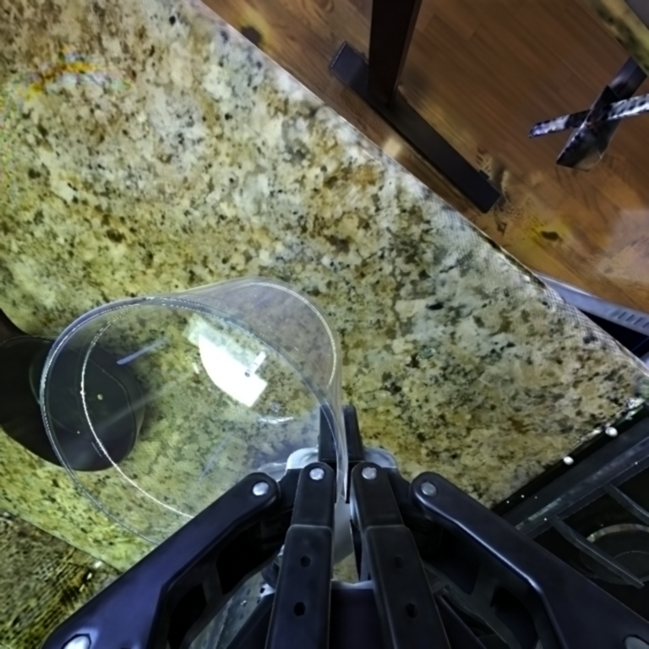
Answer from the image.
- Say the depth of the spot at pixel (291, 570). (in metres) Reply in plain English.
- That's 0.066 metres.
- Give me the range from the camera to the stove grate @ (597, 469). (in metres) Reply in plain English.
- The camera is 0.261 metres from the stove grate @ (597, 469).
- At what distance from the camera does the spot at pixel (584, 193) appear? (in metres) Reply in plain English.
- It's roughly 0.979 metres from the lens.
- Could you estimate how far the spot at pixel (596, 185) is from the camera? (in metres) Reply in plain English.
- Depth: 0.969 metres.
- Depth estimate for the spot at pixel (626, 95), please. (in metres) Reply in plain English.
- Looks like 0.262 metres.
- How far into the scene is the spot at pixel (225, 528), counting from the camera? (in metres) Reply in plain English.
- Around 0.080 metres.
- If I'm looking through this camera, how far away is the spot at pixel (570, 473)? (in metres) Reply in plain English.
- Roughly 0.277 metres.
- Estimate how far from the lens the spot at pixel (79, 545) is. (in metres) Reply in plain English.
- Estimated at 0.417 metres.
